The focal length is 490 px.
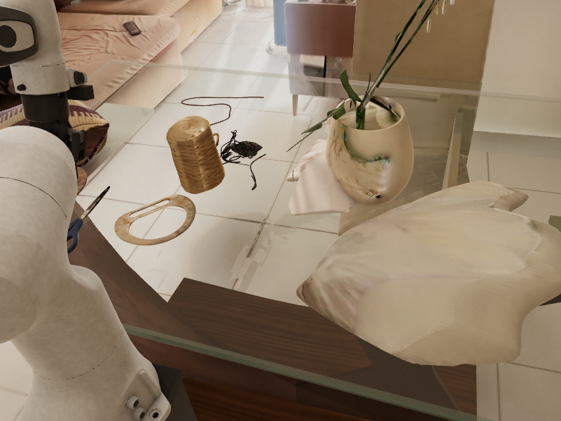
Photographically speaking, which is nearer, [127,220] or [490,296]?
[490,296]

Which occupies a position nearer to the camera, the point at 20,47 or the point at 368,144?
the point at 20,47

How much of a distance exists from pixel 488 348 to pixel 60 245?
575 millimetres

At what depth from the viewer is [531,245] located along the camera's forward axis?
74.3cm

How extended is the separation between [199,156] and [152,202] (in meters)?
0.15

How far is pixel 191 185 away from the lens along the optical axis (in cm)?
104.2

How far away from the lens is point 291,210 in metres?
0.98

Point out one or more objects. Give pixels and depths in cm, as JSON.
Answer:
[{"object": "marbled ring handle", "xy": [123, 221], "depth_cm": 99.4}, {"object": "scissors", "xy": [77, 225], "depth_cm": 99.1}, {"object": "plastic bag", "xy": [475, 253], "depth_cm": 73.4}, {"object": "potted orchid", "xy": [364, 155], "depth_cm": 91.6}, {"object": "crumpled cloth", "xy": [311, 192], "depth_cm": 97.6}]

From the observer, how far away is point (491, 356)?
69.4 centimetres

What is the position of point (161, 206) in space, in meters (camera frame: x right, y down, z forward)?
(-0.249, -0.008, 1.024)

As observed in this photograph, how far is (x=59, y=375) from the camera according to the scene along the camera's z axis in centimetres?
55.4

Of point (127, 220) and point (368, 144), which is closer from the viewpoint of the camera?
point (368, 144)

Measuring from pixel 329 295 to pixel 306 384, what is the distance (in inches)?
26.82

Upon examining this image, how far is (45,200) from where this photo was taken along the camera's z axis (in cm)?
45.7

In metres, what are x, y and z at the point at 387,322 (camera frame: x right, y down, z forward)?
(0.157, 0.165, 0.716)

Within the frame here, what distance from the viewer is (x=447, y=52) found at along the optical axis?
4.960 feet

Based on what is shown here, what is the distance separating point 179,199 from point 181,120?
165 millimetres

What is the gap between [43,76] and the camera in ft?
2.71
